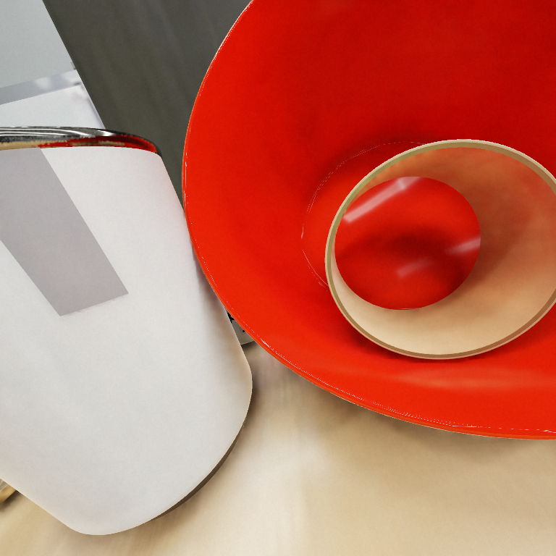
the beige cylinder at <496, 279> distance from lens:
85 millimeters
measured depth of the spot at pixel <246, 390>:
84 millimeters
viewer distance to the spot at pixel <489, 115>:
102 millimeters
